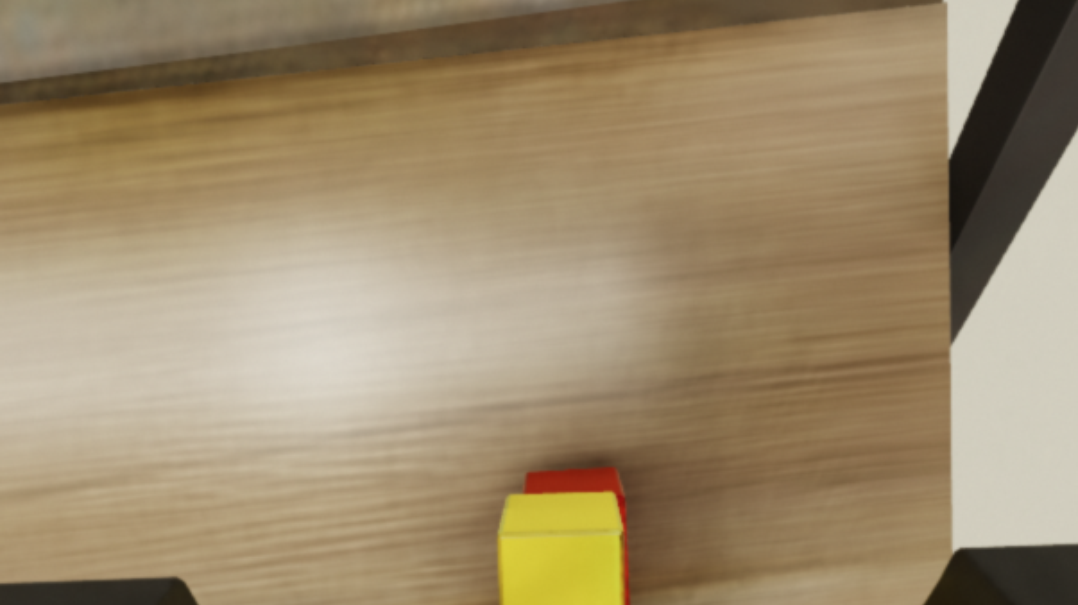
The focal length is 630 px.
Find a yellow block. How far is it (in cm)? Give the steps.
Pixel: (566, 584)
Edges: (497, 584), (624, 584)
Span in pixels = 624 − 497 = 127 px
Real span ≈ 3.1 cm
Distance = focal length × real span ÷ span in pixels = 630 × 3.1 ÷ 127 = 15.4 cm
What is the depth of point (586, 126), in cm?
19.2
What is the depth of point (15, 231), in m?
0.194
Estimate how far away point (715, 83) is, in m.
0.191
